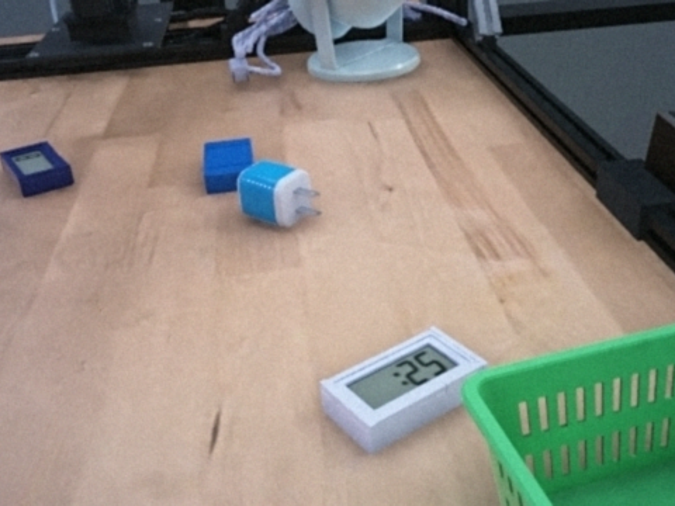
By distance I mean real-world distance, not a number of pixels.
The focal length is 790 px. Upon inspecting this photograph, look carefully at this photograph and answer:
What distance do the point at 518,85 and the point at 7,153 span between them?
1.264ft

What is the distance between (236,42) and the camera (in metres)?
0.75

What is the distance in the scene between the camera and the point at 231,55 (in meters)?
0.81

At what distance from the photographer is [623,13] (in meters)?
0.83

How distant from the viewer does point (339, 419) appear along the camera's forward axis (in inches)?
12.50

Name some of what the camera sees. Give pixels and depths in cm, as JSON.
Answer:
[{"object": "blue rectangular box", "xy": [225, 153], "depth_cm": 54.9}, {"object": "blue charger plug", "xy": [272, 191], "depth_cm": 46.2}, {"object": "white lamp", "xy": [395, 62], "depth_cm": 72.4}]

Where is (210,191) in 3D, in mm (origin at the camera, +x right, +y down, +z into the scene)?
(-83, -40, 525)

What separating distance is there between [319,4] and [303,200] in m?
0.28

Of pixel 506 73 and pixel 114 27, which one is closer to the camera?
pixel 506 73

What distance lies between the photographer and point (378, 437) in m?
0.30

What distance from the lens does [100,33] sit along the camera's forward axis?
0.79 metres

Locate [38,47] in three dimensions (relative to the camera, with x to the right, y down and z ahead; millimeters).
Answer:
(-300, -207, 809)

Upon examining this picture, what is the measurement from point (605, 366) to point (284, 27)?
0.60 meters

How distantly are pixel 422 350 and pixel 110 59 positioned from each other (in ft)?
1.92

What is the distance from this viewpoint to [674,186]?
0.43 m

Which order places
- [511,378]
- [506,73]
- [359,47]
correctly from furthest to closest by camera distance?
1. [359,47]
2. [506,73]
3. [511,378]

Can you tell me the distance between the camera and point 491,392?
0.26 meters
